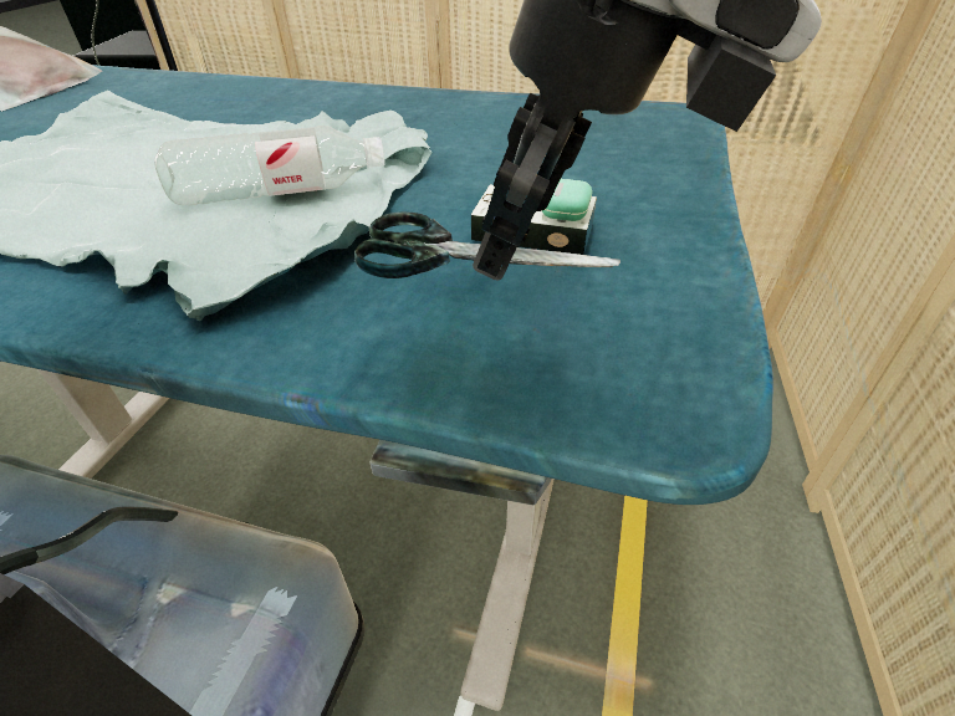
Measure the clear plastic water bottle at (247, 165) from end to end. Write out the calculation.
Actual size ≈ 20.9 cm
Endpoints: (157, 174), (367, 154)
Size in pixels = sqrt((367 - 157)^2 + (174 - 154)^2) = 211 px
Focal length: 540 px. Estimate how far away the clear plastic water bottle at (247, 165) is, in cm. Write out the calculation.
Distance from the camera = focal length * actual size / size in pixels = 540 * 20.9 / 211 = 53.5 cm
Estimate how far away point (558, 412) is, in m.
0.367
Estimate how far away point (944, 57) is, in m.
0.919
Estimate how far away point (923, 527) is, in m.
0.809
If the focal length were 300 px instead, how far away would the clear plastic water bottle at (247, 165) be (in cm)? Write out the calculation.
Distance from the camera = focal length * actual size / size in pixels = 300 * 20.9 / 211 = 29.7 cm
